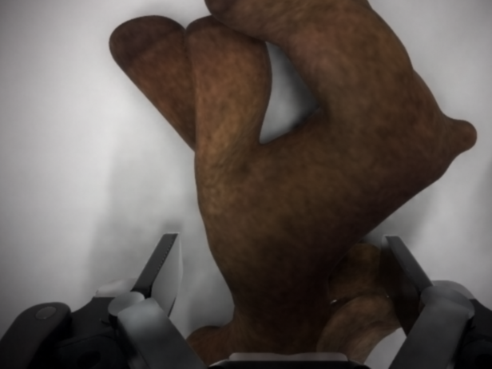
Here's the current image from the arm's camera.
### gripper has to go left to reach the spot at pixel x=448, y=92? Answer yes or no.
no

